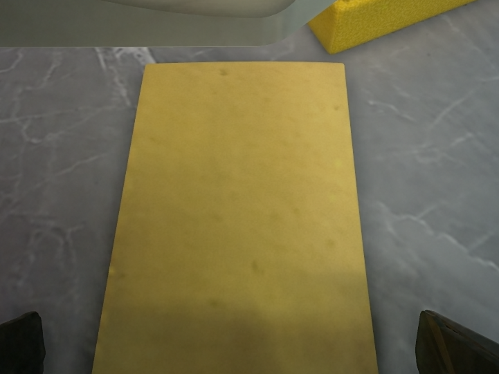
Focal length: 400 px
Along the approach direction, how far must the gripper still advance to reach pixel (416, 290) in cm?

2.5 centimetres.

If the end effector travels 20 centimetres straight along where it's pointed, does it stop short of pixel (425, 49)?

No.

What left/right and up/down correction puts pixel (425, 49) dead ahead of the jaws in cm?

7.6 centimetres right; 7.0 centimetres up.

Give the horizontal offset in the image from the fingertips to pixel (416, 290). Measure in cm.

5.6 centimetres right.

